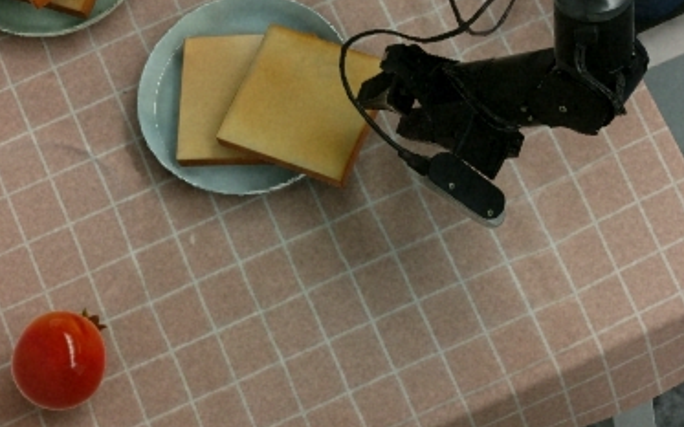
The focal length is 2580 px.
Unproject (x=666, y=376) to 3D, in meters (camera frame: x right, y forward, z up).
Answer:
(0.258, 2.049, -0.130)

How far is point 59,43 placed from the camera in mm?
2173

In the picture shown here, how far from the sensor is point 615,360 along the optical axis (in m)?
2.010

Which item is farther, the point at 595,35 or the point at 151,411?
the point at 151,411

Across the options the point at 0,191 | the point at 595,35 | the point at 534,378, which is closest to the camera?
the point at 595,35

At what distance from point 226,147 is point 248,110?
0.116 ft

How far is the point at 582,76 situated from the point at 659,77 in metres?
0.722

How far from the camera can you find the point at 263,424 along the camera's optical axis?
2014mm

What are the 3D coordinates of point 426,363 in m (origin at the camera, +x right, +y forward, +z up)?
(0.066, 2.013, -0.117)

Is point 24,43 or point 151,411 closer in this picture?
point 151,411

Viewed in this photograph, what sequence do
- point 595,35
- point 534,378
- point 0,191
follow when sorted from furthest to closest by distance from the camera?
point 0,191, point 534,378, point 595,35

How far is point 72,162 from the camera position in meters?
2.128

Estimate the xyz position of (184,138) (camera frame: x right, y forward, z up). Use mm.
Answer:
(-128, 2100, 61)

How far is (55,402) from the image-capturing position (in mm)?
1997

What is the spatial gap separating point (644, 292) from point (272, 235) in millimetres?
302

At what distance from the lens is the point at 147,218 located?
2.097 meters

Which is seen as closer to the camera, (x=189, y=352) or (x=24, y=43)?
(x=189, y=352)

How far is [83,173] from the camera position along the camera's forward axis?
6.963 feet

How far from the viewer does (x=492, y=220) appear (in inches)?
76.97

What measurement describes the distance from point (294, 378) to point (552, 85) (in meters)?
0.337

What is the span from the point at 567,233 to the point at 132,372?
1.186 feet

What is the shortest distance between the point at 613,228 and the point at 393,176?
7.22 inches

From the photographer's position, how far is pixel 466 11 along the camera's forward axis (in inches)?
83.73
